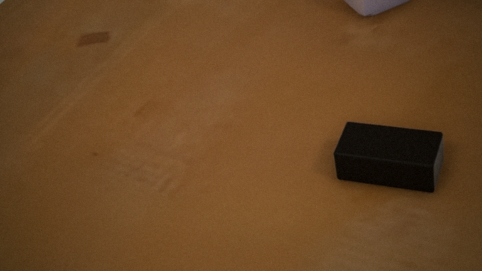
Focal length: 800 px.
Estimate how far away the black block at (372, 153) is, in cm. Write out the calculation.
Actual size: about 5.3 cm
Endpoints: (335, 148), (442, 163)
Size in the image = sqrt((442 - 335)^2 + (163 - 148)^2) = 108 px
Depth = focal length * actual size / size in the image = 800 * 5.3 / 108 = 39.3 cm
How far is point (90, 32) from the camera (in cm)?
57.3
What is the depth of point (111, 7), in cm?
59.4
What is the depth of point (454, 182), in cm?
40.2
